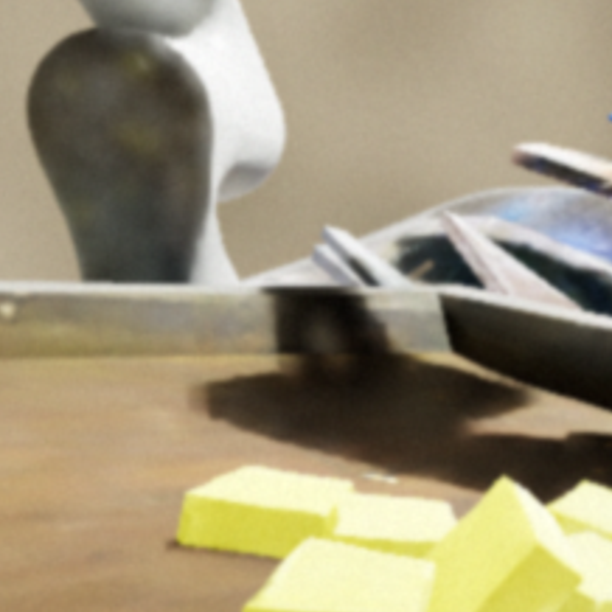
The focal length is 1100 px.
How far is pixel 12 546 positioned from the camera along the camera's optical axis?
324 millimetres

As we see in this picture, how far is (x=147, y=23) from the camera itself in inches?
31.73

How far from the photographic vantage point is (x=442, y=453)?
19.36 inches

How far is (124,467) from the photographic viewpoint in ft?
1.381

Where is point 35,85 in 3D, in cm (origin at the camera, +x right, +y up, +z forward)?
(-16.3, 13.1, 69.7)

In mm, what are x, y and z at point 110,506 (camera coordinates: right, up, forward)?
(-66, -68, 371)

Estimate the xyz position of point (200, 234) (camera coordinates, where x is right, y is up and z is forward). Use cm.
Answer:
(-6.9, 4.6, 74.2)

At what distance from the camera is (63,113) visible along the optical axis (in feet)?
2.236

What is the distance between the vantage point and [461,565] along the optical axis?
287 mm

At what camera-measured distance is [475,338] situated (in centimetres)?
70.8

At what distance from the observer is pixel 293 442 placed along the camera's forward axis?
0.486 m

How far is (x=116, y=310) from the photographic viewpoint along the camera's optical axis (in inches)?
22.97
